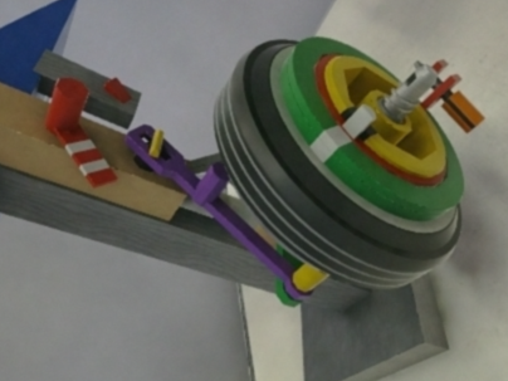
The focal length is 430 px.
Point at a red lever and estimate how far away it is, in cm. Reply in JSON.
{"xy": [69, 112], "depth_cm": 22.4}
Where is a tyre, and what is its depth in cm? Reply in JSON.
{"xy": [352, 247], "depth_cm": 19.7}
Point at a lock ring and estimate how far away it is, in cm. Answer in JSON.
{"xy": [358, 127], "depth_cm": 20.1}
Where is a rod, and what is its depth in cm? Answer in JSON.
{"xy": [210, 191], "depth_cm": 24.4}
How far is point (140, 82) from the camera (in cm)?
81.9
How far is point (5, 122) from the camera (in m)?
0.224
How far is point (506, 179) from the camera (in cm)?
32.1
